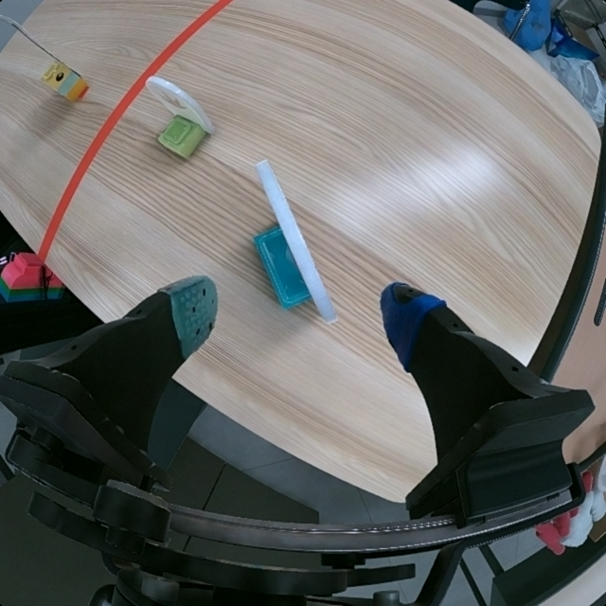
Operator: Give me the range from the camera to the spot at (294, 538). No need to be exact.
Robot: Close to 5 cm.
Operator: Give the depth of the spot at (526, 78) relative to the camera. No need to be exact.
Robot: I'd estimate 22 cm.
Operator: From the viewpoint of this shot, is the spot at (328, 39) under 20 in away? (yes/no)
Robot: yes
